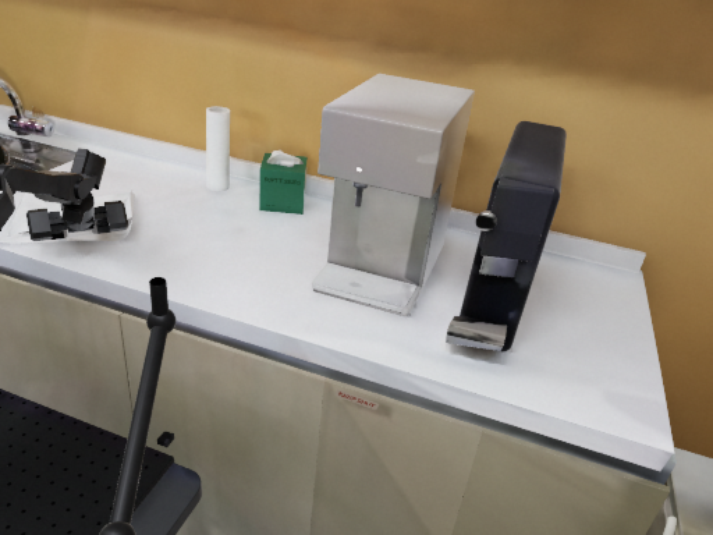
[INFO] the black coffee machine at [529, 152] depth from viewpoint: 105cm
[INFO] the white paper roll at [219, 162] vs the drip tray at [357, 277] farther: the white paper roll
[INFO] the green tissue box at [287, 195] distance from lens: 147cm
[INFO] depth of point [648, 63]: 121cm
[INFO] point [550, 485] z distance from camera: 104cm
